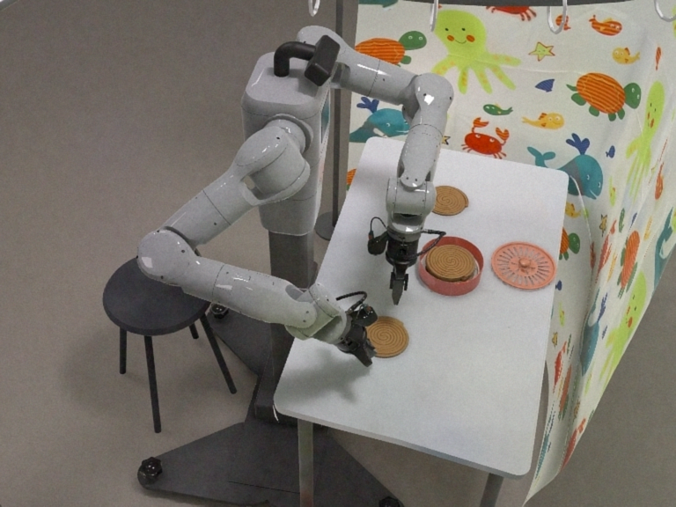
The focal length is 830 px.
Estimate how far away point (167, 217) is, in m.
3.247
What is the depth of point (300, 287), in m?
2.175
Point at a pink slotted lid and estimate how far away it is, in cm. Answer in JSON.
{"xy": [525, 267], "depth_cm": 207.2}
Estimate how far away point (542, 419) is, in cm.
263.5
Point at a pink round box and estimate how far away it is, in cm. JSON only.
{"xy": [446, 240], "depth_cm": 208.7}
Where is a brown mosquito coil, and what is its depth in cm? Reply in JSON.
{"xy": [442, 264], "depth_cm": 203.2}
